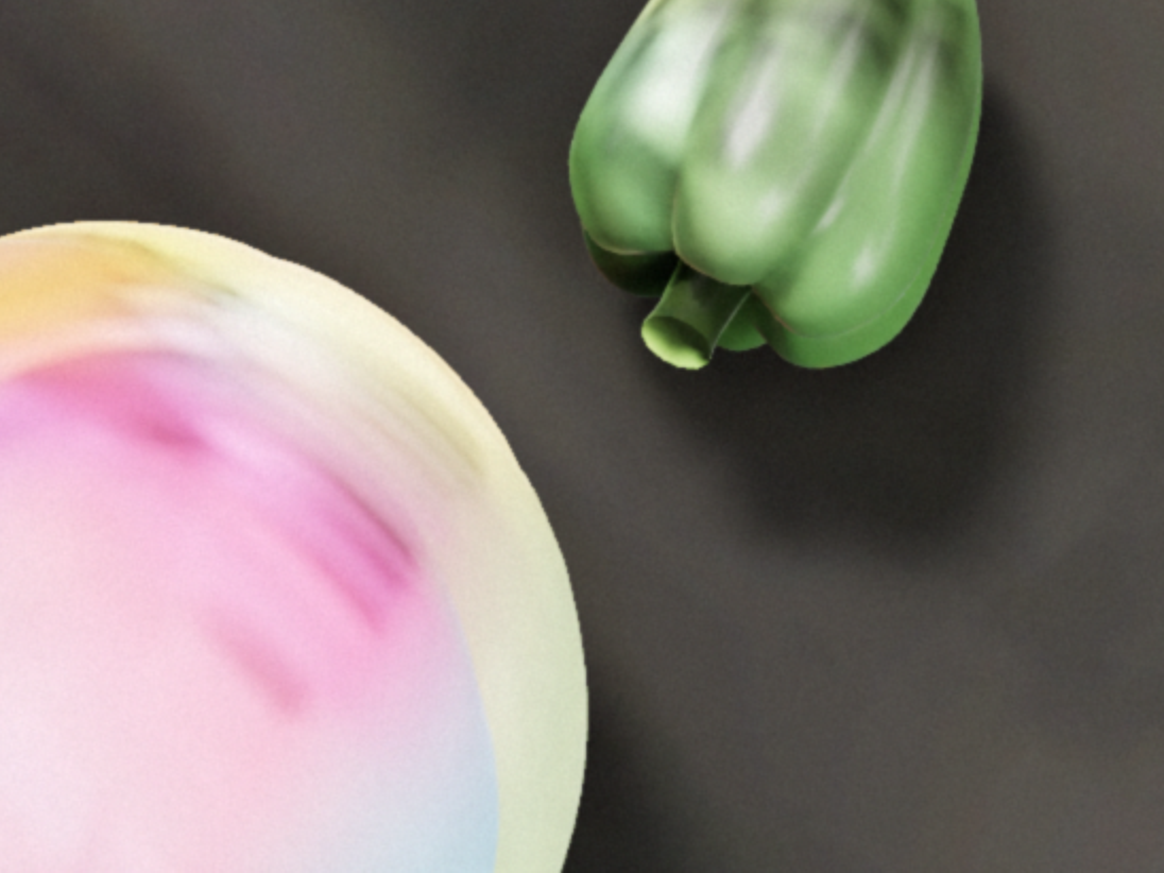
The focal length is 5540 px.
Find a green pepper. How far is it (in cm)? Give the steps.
Location: (757, 141)
Endpoints: (601, 76), (961, 196)
Apparent span = √((961 − 601)² + (196 − 76)²) = 379 px
Actual span ≈ 4.4 cm
Depth = focal length × actual span / apparent span = 5540 × 4.4 / 379 = 64.3 cm
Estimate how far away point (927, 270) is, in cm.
65.3
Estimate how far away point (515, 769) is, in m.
0.594
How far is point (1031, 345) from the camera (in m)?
0.673
